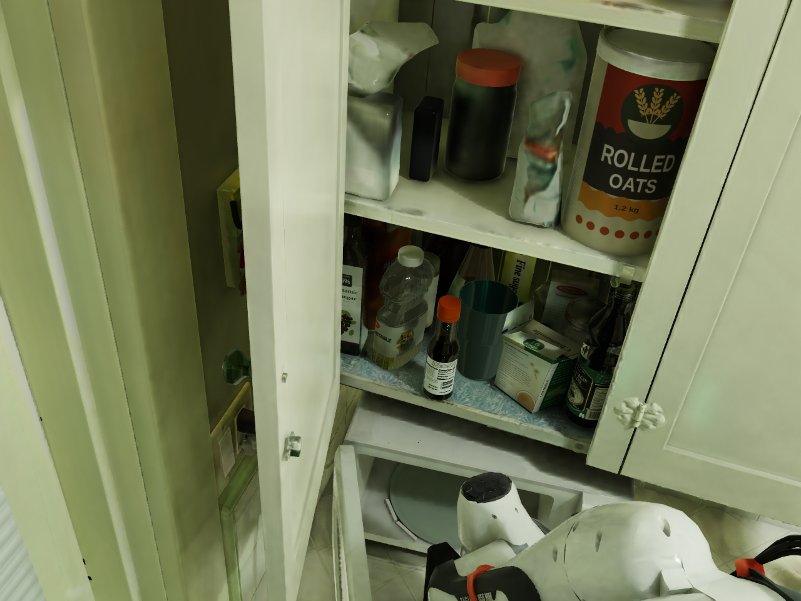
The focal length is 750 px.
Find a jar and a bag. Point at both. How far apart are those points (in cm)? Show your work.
Jar: at (480, 148), depth ≈ 100.8 cm
Bag: at (395, 46), depth ≈ 91.1 cm
Difference in the image plane ≈ 15.3 cm
Depth difference = 100.8 - 91.1 = 9.7 cm
Straight-line distance = √(difference in the image plane² + depth difference²) = √(15.3² + 9.7²) = 18.1 cm
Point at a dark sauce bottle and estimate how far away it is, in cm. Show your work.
Pixel: (440, 372)
Edge pixels: (426, 357), (457, 361)
Size in the image = √((457 - 426)² + (361 - 357)²) = 31 px
Physical size ≈ 4.5 cm
Depth = focal length × physical size / size in the image = 750 × 4.5 / 31 = 108.9 cm
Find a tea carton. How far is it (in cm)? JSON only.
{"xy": [539, 372], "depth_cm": 107.2}
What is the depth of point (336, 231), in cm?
92.5
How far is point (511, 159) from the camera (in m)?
1.105
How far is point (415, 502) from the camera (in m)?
1.357
